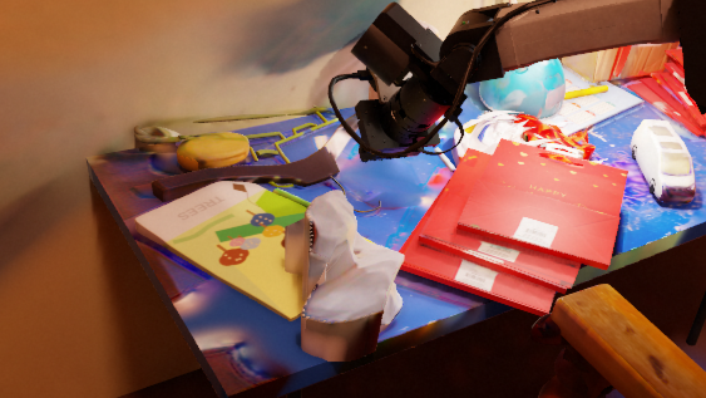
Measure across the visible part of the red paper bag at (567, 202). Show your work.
Physical size ~ 19.3 cm
Endpoints: (480, 179), (619, 217)
Apparent size = sqrt((619 - 480)**2 + (217 - 179)**2) = 144 px
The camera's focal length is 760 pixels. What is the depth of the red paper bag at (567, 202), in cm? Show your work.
Distance = focal length * physical size / apparent size = 760 * 19.3 / 144 = 101.9 cm
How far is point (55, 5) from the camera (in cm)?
92.2
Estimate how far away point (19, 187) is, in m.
1.04
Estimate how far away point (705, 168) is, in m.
1.25
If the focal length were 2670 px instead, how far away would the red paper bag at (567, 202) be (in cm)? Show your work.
Distance = focal length * physical size / apparent size = 2670 * 19.3 / 144 = 357.9 cm
